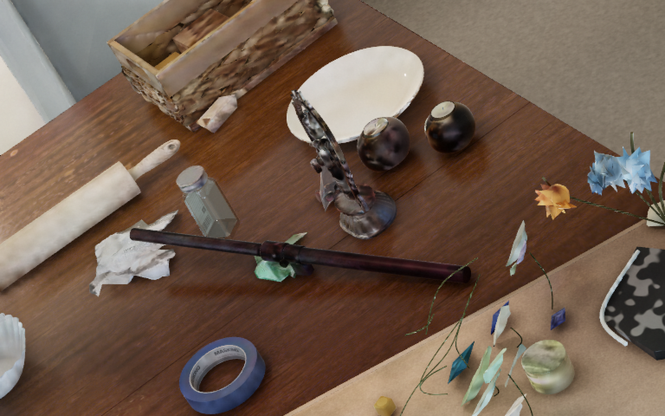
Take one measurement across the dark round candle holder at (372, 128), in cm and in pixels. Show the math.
Real size ≈ 3.9 cm
Opposite edges: (364, 135), (387, 119)
Size in the image = √((387 − 364)² + (135 − 119)²) = 28 px
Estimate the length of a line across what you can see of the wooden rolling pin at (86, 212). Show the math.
Real size ≈ 5.7 cm
Opposite edges: (73, 193), (95, 224)
Size in the image = √((95 − 73)² + (224 − 193)²) = 38 px
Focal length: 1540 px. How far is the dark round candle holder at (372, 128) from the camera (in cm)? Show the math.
Distance = focal length × real size ÷ size in the image = 1540 × 3.9 ÷ 28 = 214.5 cm
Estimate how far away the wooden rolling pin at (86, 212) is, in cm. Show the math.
Distance = focal length × real size ÷ size in the image = 1540 × 5.7 ÷ 38 = 231.0 cm
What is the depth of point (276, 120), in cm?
236.0
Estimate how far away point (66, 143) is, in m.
2.570
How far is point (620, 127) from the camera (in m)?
3.253
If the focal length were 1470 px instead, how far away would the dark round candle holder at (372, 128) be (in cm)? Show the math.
Distance = focal length × real size ÷ size in the image = 1470 × 3.9 ÷ 28 = 204.8 cm
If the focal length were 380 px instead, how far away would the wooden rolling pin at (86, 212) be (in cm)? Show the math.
Distance = focal length × real size ÷ size in the image = 380 × 5.7 ÷ 38 = 57.0 cm
